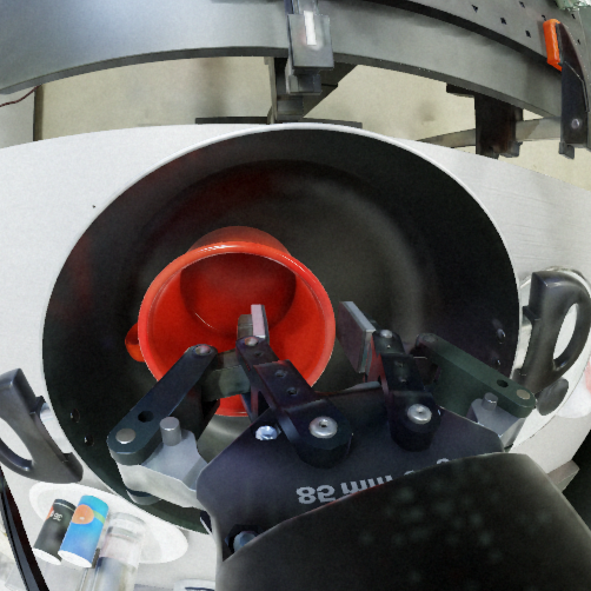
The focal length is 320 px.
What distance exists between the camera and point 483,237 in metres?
0.133

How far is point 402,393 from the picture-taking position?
0.084 meters

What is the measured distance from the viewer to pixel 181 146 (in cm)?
18.0

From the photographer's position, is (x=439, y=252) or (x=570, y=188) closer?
(x=439, y=252)

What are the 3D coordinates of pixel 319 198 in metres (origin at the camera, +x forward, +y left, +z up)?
(0.203, -0.017, 0.063)

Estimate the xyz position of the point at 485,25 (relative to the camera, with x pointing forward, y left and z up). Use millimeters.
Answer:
(127, -129, 162)

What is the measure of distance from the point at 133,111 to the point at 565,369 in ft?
4.041

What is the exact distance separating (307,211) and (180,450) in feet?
0.547

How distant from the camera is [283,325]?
215mm

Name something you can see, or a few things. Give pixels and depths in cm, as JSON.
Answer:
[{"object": "blue salt shaker", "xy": [82, 519], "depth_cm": 25.0}]

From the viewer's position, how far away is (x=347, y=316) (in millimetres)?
156

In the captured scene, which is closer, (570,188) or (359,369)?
(359,369)

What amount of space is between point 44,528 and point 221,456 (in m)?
0.417

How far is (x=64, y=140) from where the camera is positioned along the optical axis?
161 mm

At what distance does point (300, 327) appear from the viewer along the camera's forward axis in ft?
0.619

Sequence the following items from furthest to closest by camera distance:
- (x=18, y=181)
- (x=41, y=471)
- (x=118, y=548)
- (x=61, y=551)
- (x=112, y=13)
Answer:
1. (x=118, y=548)
2. (x=61, y=551)
3. (x=18, y=181)
4. (x=41, y=471)
5. (x=112, y=13)

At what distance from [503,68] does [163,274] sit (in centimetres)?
24.7

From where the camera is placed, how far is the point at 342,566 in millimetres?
30
